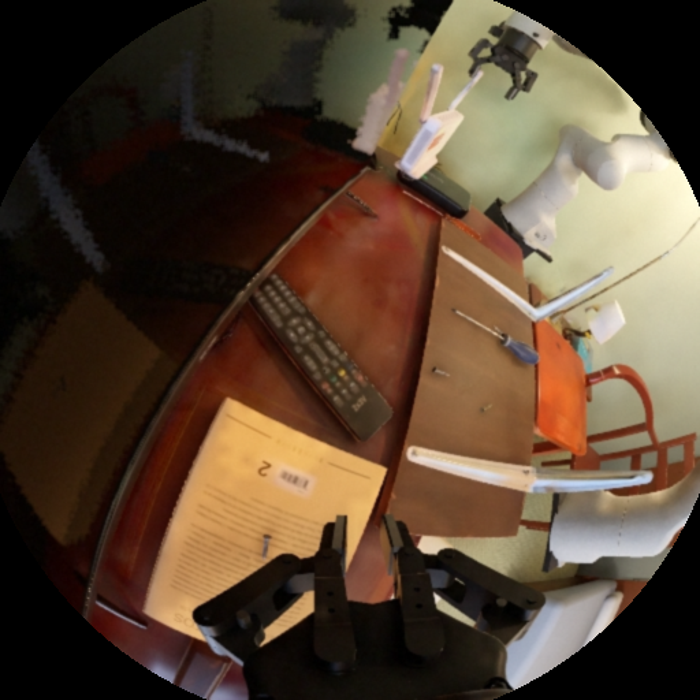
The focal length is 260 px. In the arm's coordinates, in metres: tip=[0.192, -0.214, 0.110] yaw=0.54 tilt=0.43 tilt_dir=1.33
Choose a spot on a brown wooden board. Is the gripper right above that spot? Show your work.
Brown wooden board: pixel (475, 455)
Going straight down, the gripper lands at: (336, 508)
Gap right in the picture ≈ 0.182 m
Gap up in the picture ≈ 0.034 m
Picture right, in the arm's axes = (cos(yaw), sin(yaw)) = (cos(0.54), sin(0.54)) = (0.858, 0.514)
Picture up, in the arm's axes = (-sin(yaw), cos(yaw)) = (-0.514, 0.858)
Move = gap right × picture right + gap up × picture up = 0.182 × (0.858, 0.514) + 0.034 × (-0.514, 0.858) = (0.139, 0.123) m
Target = tip + move = (0.192, -0.214) + (0.139, 0.123) = (0.331, -0.091) m
Distance to move = √(0.139² + 0.123²) = 0.186 m
Lined up (within 0.02 m)? 0.186 ≥ 0.02, so no
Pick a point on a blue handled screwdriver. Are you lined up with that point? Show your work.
Blue handled screwdriver: pixel (531, 356)
Going straight down, the gripper lands at: (336, 508)
Gap right in the picture ≈ 0.311 m
Gap up in the picture ≈ 0.170 m
Picture right, in the arm's axes = (cos(yaw), sin(yaw)) = (cos(0.54), sin(0.54)) = (0.858, 0.514)
Picture up, in the arm's axes = (-sin(yaw), cos(yaw)) = (-0.514, 0.858)
Move = gap right × picture right + gap up × picture up = 0.311 × (0.858, 0.514) + 0.170 × (-0.514, 0.858) = (0.179, 0.306) m
Target = tip + move = (0.192, -0.214) + (0.179, 0.306) = (0.371, 0.092) m
Distance to move = √(0.179² + 0.306²) = 0.355 m
Lined up (within 0.02 m)? 0.355 ≥ 0.02, so no
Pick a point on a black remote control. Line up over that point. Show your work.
Black remote control: pixel (347, 384)
Going straight down, the gripper lands at: (336, 508)
Gap right in the picture ≈ 0.018 m
Gap up in the picture ≈ 0.117 m
Picture right, in the arm's axes = (cos(yaw), sin(yaw)) = (cos(0.54), sin(0.54)) = (0.858, 0.514)
Picture up, in the arm's axes = (-sin(yaw), cos(yaw)) = (-0.514, 0.858)
Move = gap right × picture right + gap up × picture up = 0.018 × (0.858, 0.514) + 0.117 × (-0.514, 0.858) = (-0.045, 0.110) m
Target = tip + move = (0.192, -0.214) + (-0.045, 0.110) = (0.147, -0.104) m
Distance to move = √((-0.045)² + 0.110²) = 0.119 m
Already lined up (within 0.02 m)? 0.119 ≥ 0.02, so no
